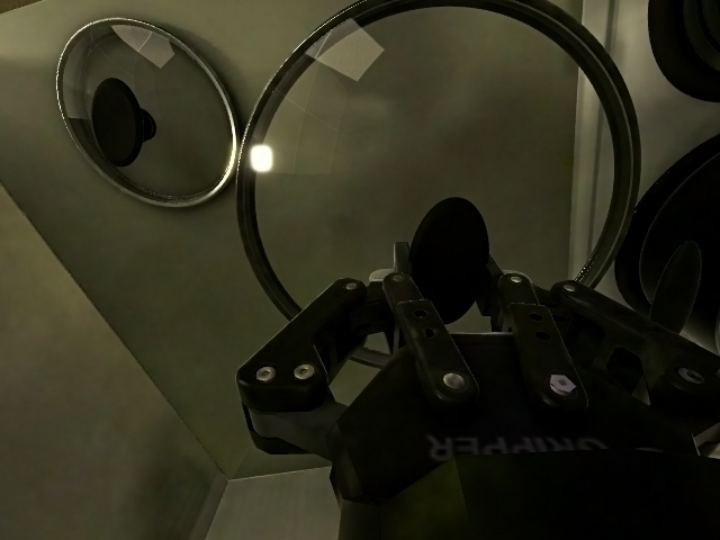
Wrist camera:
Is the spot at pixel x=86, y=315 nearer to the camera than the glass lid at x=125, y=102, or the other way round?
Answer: glass lid at x=125, y=102
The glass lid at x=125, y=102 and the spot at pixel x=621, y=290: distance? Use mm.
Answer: 513
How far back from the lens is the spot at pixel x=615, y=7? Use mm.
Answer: 243
